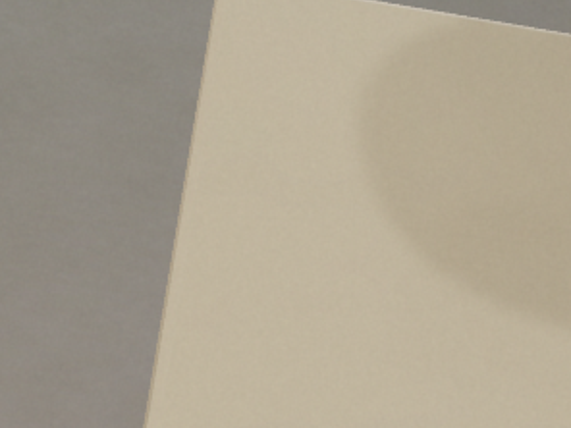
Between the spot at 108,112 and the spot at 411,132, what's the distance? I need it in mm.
1160 mm

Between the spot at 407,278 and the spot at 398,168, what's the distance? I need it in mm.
41 mm

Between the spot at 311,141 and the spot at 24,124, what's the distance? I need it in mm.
1150 mm

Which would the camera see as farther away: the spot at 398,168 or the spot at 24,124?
the spot at 24,124

